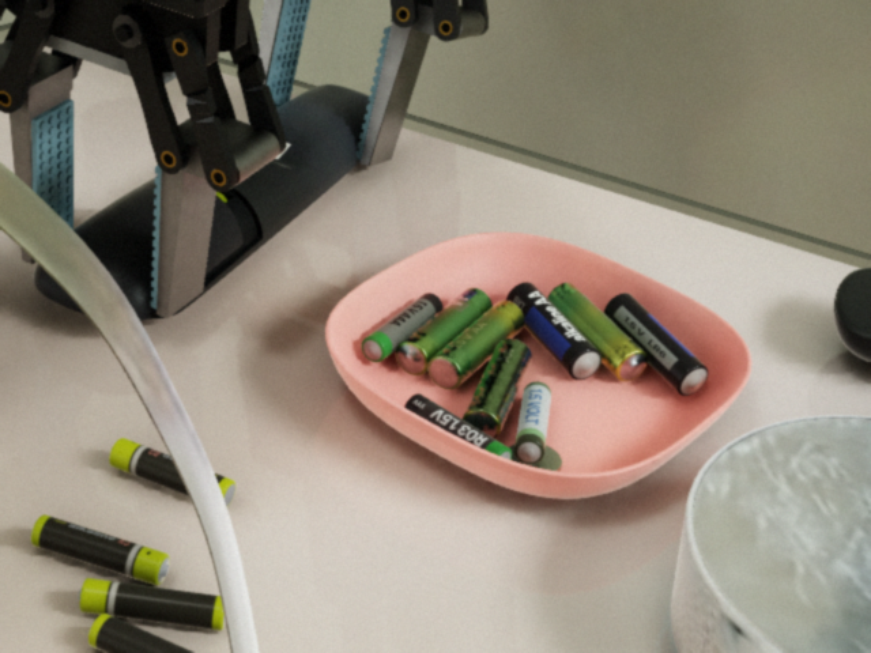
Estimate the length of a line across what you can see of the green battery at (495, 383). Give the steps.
True span ≈ 1.4 cm
Opposite edges: (481, 377), (516, 394)
Apparent span = sqrt((516 - 481)^2 + (394 - 377)^2) = 39 px
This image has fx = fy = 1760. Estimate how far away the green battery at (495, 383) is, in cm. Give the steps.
Depth = focal length * true span / apparent span = 1760 * 1.4 / 39 = 63.2 cm
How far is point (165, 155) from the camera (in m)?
0.60
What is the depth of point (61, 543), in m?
0.54
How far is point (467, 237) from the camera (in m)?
0.69
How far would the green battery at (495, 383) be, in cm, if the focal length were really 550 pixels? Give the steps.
Depth = focal length * true span / apparent span = 550 * 1.4 / 39 = 19.7 cm
